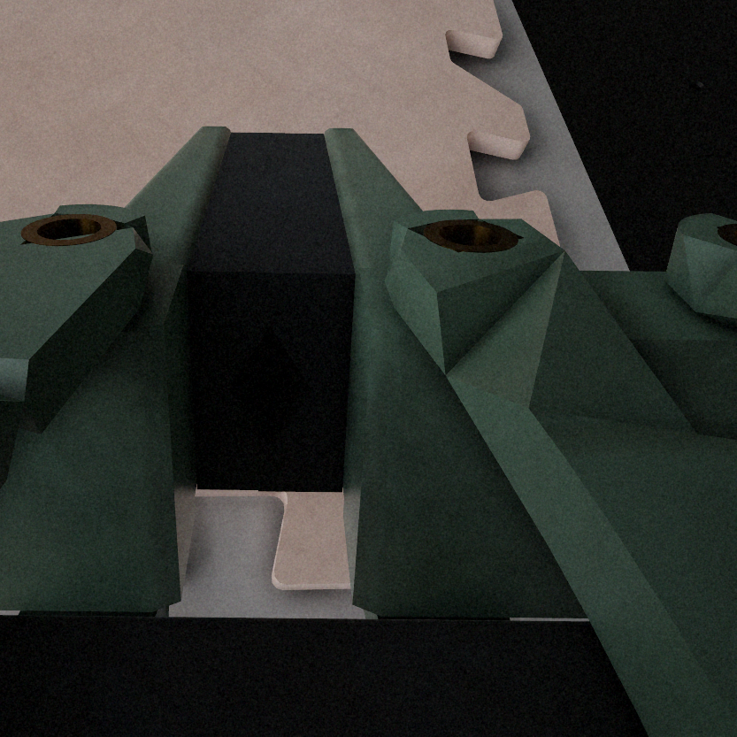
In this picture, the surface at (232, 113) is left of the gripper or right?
left
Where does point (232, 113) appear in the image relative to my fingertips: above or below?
above
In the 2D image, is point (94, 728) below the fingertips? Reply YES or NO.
YES
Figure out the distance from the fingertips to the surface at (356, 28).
159 mm
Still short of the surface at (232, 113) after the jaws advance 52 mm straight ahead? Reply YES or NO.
YES
